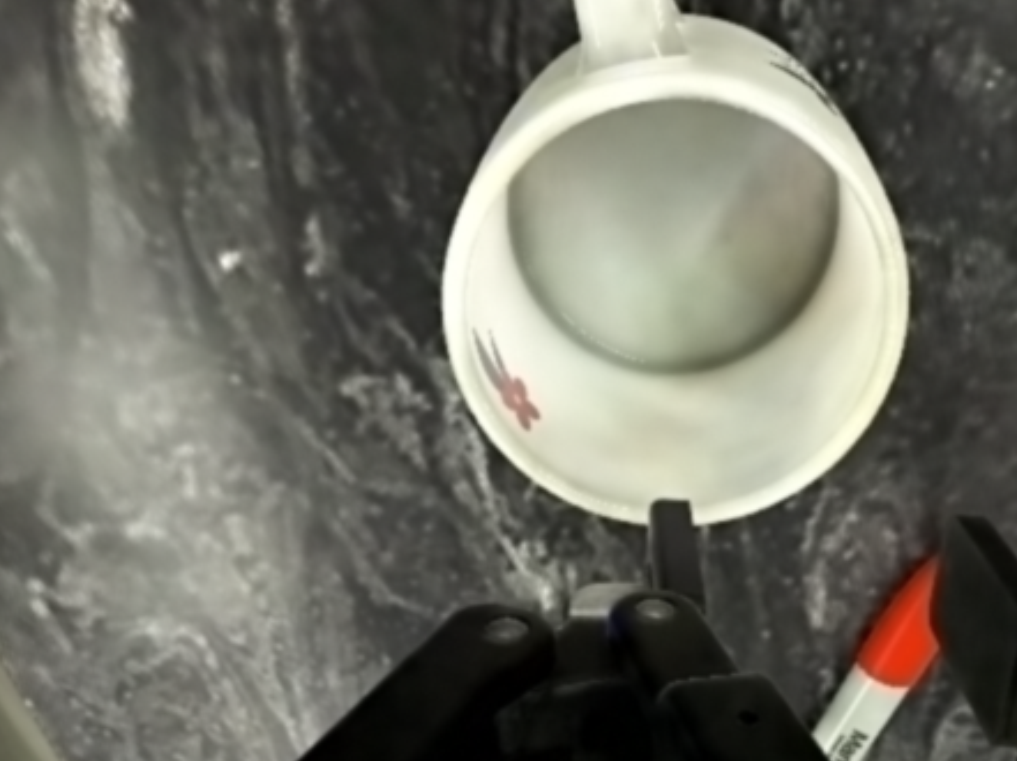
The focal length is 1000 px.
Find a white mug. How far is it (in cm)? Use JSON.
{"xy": [688, 185], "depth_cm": 27.3}
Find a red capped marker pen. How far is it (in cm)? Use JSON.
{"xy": [859, 709], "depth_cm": 34.2}
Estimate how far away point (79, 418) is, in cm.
31.8
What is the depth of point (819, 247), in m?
0.28
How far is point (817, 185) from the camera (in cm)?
27.2
